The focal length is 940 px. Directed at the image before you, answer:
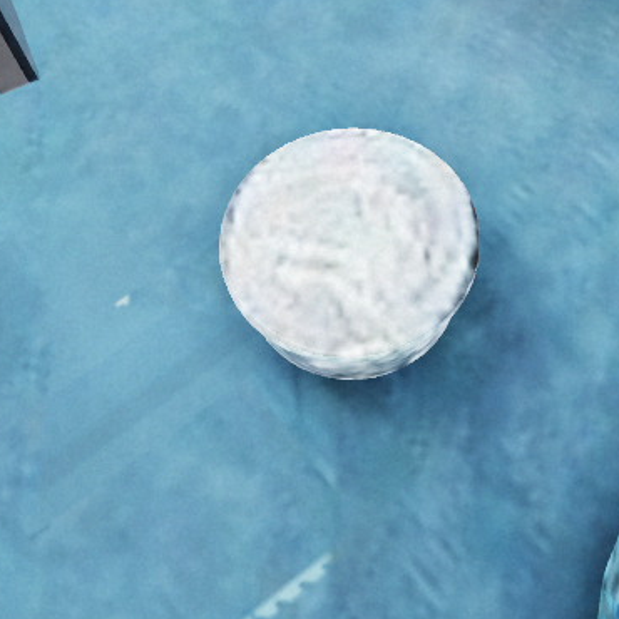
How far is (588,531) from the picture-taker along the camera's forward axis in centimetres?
22.5

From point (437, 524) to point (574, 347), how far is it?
0.06m

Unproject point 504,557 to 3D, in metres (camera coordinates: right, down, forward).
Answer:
(0.046, 0.058, 0.224)

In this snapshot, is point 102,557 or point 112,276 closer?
point 102,557

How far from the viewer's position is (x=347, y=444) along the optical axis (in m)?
0.24

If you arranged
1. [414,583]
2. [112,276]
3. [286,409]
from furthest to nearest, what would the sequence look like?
[112,276] → [286,409] → [414,583]

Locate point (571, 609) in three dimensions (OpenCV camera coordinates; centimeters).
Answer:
(5.9, 6.8, 21.9)

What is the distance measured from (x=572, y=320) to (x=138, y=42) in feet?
0.53

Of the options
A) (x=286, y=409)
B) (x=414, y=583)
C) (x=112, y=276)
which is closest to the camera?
(x=414, y=583)

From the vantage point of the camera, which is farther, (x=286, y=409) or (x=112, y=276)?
(x=112, y=276)

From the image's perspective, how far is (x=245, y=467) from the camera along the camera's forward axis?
23.8 cm

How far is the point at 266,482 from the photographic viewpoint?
236 mm

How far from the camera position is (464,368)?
24.4 centimetres

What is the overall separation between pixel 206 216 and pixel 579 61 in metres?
0.12

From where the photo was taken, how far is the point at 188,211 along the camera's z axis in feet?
0.89

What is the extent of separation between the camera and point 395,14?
0.29 m

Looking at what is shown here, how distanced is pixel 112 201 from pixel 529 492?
14.2 centimetres

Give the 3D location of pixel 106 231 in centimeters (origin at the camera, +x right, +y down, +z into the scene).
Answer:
(-5.9, -2.3, 27.0)

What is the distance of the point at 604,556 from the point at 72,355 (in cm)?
14.4

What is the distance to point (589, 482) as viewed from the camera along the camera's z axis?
0.23m

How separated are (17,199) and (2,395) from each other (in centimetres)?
6.2

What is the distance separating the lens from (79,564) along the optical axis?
0.23m
